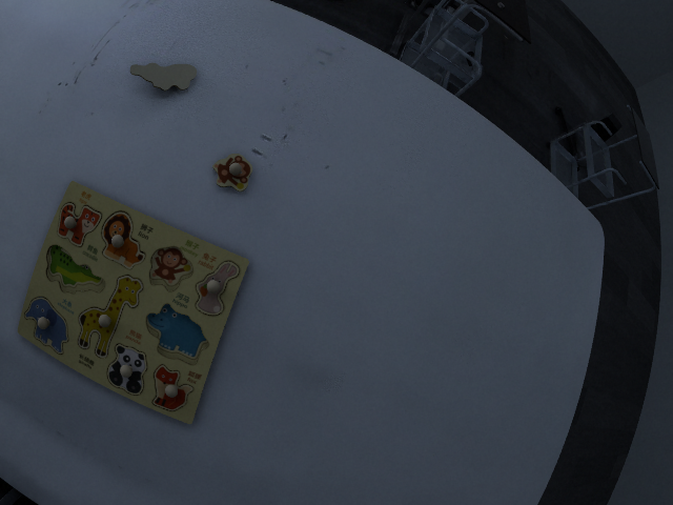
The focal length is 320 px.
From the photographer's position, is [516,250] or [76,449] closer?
[76,449]

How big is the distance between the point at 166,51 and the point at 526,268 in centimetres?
58.5

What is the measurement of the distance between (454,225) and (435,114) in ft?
0.537

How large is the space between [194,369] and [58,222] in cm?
21.3

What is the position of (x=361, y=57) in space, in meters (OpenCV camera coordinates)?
(0.034, -0.272, 0.387)

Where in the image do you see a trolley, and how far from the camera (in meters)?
[442, 46], 1.077 meters

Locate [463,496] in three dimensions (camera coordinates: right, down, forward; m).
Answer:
(0.185, 0.355, 0.344)

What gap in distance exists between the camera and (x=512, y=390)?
0.389 m

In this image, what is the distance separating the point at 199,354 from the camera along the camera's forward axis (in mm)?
278

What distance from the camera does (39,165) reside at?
0.244 meters

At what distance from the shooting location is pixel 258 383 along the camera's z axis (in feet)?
0.964

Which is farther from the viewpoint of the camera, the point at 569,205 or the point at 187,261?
the point at 569,205

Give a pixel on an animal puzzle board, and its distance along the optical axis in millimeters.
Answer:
(77, 284), 247 millimeters

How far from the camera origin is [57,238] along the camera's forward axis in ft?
0.795

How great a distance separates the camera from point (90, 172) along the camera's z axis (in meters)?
0.266

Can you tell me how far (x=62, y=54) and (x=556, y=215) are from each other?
818 mm

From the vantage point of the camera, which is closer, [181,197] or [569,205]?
[181,197]

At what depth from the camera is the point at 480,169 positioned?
42.0cm

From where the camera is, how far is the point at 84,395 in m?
0.234
